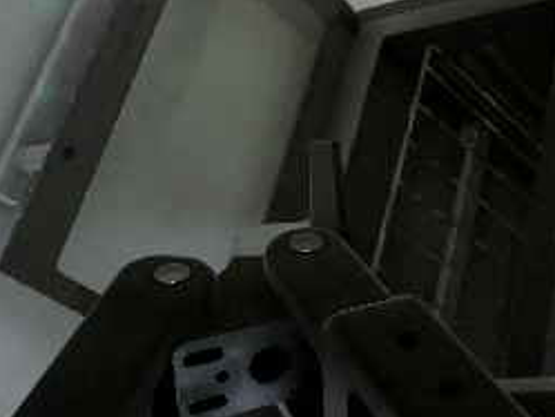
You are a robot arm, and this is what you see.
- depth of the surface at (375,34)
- About 590 millimetres.
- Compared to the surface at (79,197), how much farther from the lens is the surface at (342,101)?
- About 161 millimetres.
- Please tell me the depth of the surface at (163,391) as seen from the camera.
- About 121 millimetres.
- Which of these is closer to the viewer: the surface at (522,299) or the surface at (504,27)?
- The surface at (522,299).
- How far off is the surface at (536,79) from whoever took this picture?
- About 578 millimetres.
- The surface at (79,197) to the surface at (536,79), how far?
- About 321 millimetres.
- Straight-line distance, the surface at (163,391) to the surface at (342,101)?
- About 471 millimetres.
